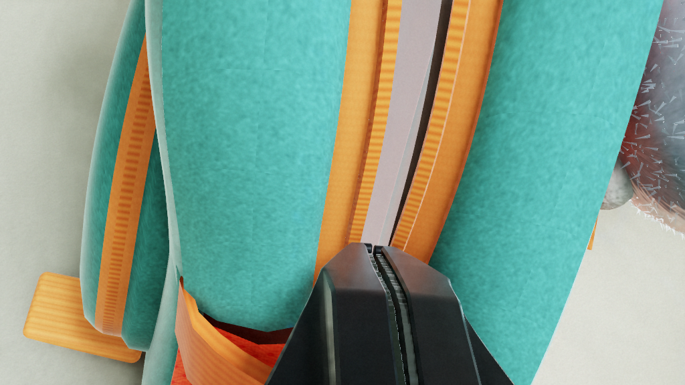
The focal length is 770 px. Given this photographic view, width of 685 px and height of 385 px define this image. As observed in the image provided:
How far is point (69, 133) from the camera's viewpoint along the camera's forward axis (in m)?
0.272

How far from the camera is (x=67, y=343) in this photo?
22.3cm

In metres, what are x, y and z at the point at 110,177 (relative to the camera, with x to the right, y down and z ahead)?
(-0.050, -0.003, 0.168)

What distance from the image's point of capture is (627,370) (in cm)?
27.9

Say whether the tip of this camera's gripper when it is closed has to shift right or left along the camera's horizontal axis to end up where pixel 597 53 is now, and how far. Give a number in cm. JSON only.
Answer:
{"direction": "right", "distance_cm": 2.7}

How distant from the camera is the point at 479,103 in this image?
0.355 feet

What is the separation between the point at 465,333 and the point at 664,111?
0.048 metres

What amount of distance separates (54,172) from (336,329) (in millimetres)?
195

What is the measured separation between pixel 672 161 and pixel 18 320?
7.28 inches

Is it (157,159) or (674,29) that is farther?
(157,159)

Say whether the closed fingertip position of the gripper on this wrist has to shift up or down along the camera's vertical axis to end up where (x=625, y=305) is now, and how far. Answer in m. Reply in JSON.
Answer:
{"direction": "down", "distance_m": 0.034}

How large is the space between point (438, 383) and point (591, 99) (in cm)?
4.3

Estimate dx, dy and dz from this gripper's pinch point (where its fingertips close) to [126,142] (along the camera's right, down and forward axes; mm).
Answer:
(-52, -21, 38)

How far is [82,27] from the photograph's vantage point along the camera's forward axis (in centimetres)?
30.7

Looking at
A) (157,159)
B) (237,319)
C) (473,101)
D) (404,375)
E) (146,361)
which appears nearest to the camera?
(404,375)

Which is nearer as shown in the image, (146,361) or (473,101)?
(473,101)

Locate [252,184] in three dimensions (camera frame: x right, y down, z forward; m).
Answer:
(-0.013, -0.001, 0.115)

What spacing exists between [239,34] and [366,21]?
0.017 metres

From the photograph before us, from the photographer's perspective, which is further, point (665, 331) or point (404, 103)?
point (665, 331)

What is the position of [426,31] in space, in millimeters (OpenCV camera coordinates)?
(18, -35, 165)

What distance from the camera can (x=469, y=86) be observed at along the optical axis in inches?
4.23

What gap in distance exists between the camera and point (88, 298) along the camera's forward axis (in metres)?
0.189

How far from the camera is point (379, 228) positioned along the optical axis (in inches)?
8.81

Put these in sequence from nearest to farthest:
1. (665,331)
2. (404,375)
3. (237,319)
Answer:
(404,375) → (237,319) → (665,331)

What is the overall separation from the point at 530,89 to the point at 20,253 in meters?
0.187

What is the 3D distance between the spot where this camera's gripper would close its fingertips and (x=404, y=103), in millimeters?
63

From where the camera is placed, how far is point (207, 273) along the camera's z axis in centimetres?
13.3
